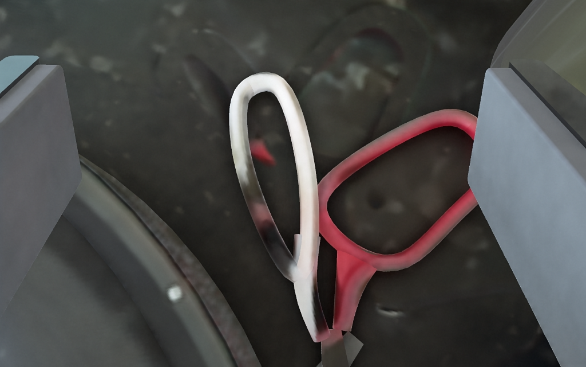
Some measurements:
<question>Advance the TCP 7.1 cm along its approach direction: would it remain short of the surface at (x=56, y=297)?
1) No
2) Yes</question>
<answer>1</answer>
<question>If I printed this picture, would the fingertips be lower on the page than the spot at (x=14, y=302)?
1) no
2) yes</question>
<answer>1</answer>
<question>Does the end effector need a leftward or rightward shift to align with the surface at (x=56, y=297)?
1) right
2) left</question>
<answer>2</answer>
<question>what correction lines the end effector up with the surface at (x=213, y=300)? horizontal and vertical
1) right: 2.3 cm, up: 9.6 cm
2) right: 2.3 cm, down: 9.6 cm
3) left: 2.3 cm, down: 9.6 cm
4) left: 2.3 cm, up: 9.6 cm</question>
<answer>3</answer>
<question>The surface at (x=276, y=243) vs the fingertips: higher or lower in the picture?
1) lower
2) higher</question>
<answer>1</answer>
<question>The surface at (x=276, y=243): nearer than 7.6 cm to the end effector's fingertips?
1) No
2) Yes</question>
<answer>1</answer>
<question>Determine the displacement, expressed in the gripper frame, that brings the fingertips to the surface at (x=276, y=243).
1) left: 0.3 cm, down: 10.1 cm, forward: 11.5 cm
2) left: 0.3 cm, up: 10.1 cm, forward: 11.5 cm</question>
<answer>1</answer>
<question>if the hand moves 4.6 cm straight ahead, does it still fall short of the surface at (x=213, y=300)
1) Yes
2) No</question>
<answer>1</answer>
